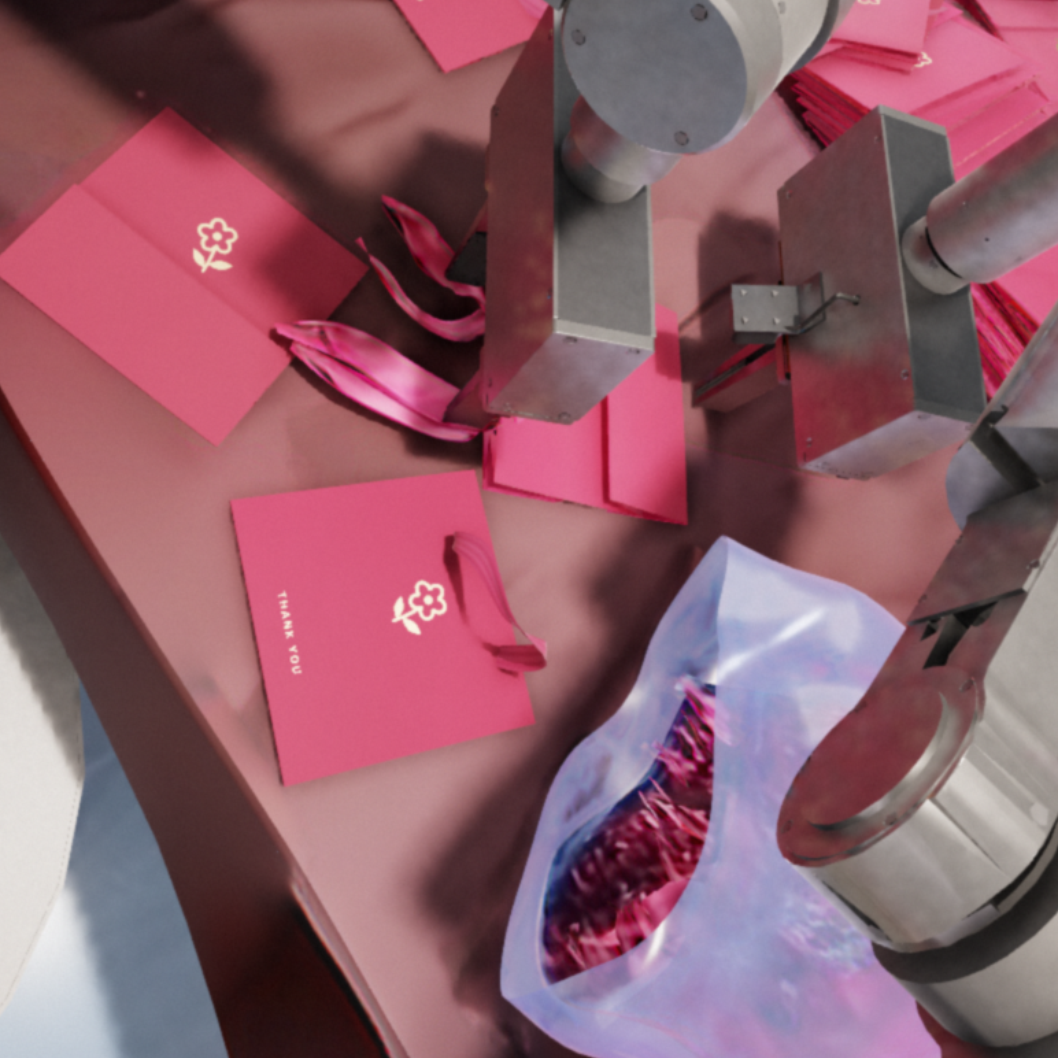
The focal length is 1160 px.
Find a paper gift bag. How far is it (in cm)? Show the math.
Position in the image: (377, 676)
Edges: (371, 482), (421, 752)
Size in the image = sqrt((421 - 371)^2 + (752 - 482)^2) = 275 px
Physical size: about 13.5 cm
Distance = focal length * physical size / size in the image = 1160 * 13.5 / 275 = 56.9 cm
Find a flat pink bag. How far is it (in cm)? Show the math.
Position in the image: (151, 258)
Edges: (74, 184), (291, 358)
Size in the image = sqrt((291 - 74)^2 + (358 - 184)^2) = 278 px
Physical size: about 13.7 cm
Distance = focal length * physical size / size in the image = 1160 * 13.7 / 278 = 57.2 cm
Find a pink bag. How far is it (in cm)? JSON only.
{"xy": [600, 469], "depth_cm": 65.6}
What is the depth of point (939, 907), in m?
0.26
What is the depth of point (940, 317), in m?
0.54
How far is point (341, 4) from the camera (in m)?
0.70
